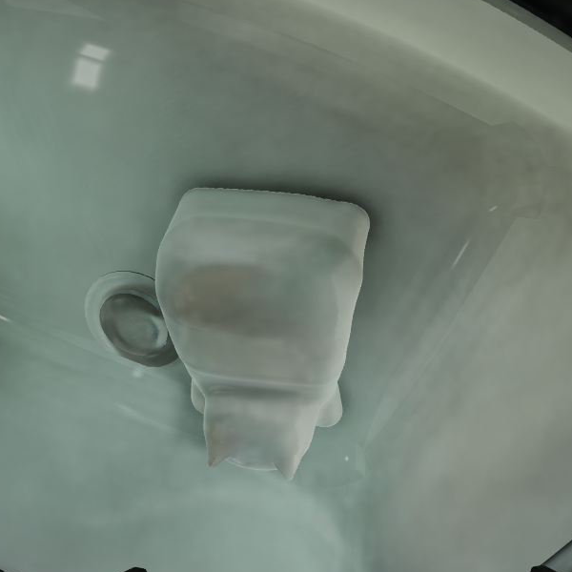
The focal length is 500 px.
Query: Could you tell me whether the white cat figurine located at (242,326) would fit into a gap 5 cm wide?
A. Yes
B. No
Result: B
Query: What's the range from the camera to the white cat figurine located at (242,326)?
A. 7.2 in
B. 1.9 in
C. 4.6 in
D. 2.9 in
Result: A
